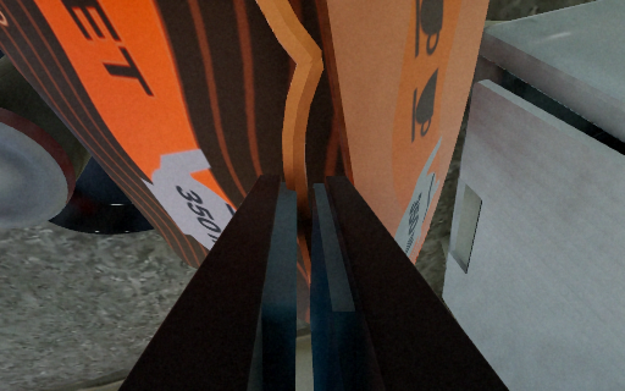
foreground pick, the surface at (x=488, y=193) vs the surface at (x=309, y=204): The surface at (x=309, y=204).
the surface at (x=227, y=194) observed depth: 12 cm.
camera depth of the surface at (x=468, y=188): 29 cm.
nearer item, the surface at (x=260, y=293) vs the surface at (x=223, y=61): The surface at (x=260, y=293).
depth reading for the surface at (x=209, y=7): 6 cm.
